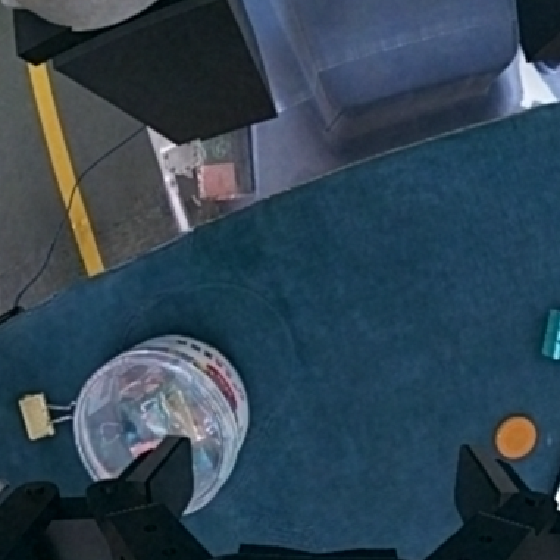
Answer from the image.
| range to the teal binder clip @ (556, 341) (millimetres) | 290 |
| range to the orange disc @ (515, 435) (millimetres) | 303 |
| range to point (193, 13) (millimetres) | 328 |
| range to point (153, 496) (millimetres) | 114 |
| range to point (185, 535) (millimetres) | 78 |
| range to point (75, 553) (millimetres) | 98 |
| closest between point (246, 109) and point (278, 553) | point (278, 553) |
